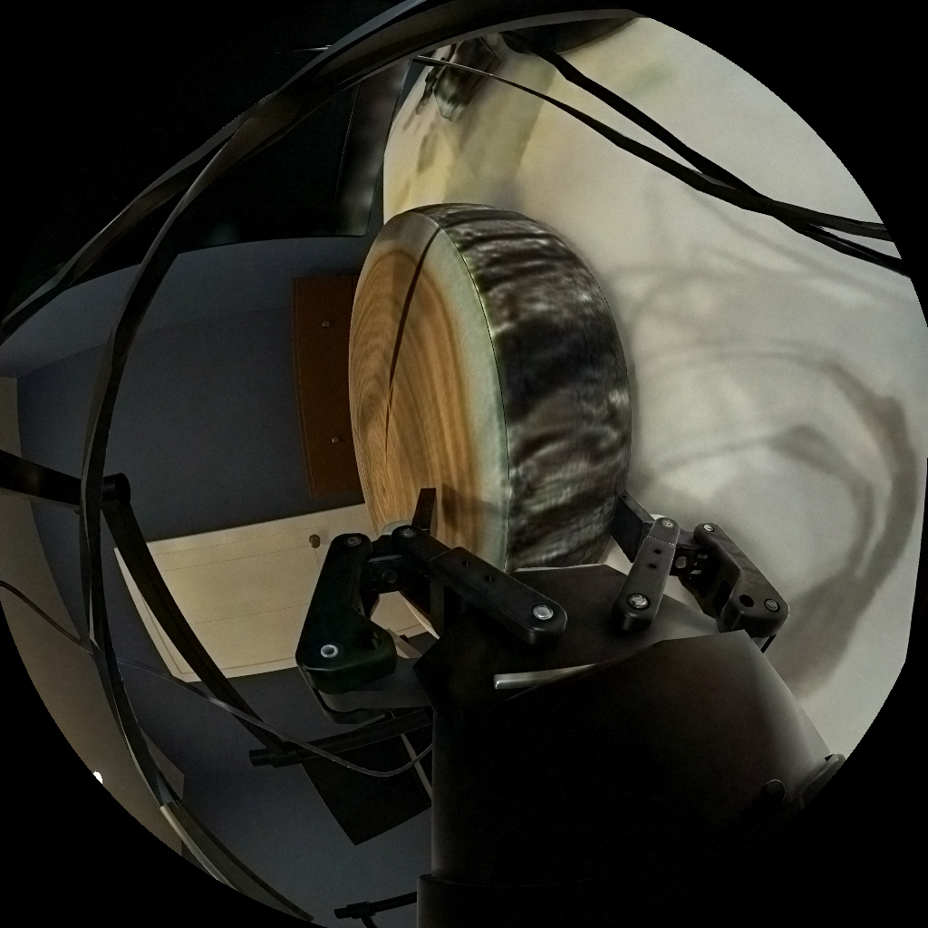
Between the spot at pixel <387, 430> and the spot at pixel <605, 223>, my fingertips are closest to the spot at pixel <387, 430>.
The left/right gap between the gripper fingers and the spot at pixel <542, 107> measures 0.025 m right.
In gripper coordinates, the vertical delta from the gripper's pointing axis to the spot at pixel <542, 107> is 0.262 m up.
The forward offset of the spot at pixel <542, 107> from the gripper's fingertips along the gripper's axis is 0.052 m.
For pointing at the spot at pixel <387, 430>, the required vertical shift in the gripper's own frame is up.
